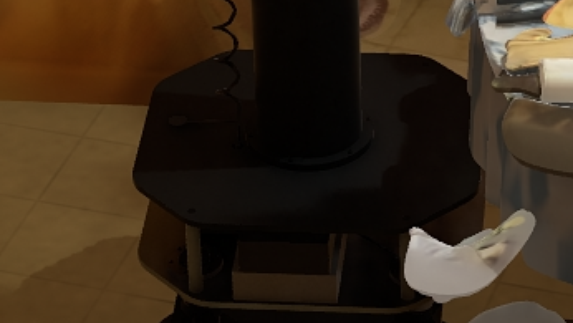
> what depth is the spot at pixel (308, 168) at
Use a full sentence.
Seen from the camera, the spot at pixel (308, 168) lies at a depth of 477 cm.
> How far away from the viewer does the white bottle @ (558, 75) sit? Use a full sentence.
The estimated depth of the white bottle @ (558, 75) from the camera is 425 cm.
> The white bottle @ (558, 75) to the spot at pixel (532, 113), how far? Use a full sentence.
The straight-line distance between the white bottle @ (558, 75) and the spot at pixel (532, 113) is 7 cm.
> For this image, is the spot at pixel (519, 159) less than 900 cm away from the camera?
yep
